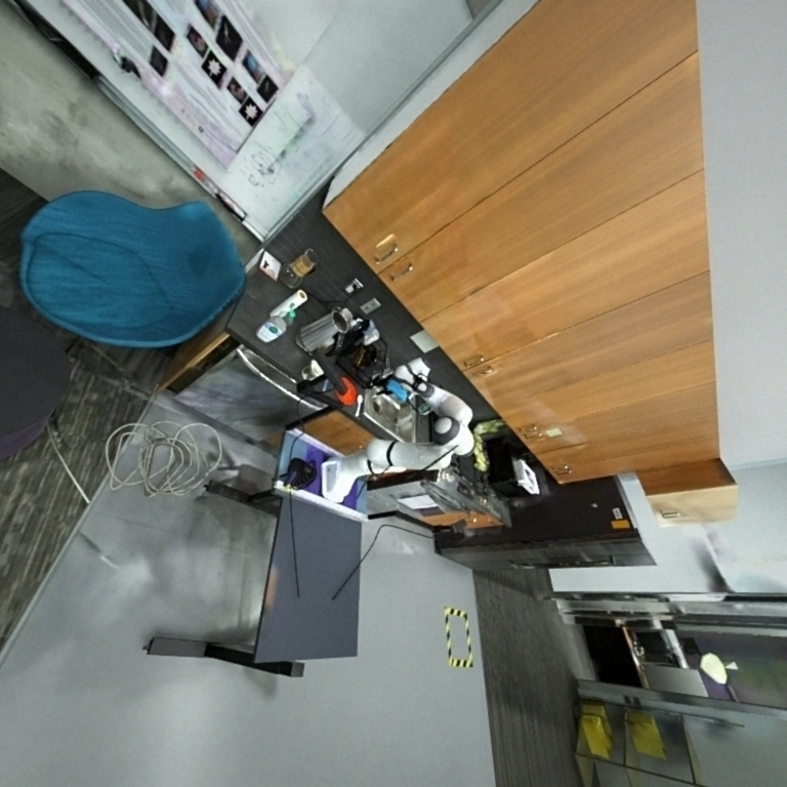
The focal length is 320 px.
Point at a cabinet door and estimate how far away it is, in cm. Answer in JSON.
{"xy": [444, 163], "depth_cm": 108.3}
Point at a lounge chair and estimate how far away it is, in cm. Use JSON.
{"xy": [83, 247], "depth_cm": 147.6}
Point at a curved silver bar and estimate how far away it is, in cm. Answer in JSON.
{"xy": [238, 385], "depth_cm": 166.7}
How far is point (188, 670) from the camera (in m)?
1.552
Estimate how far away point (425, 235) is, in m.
1.278
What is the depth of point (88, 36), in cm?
124.3
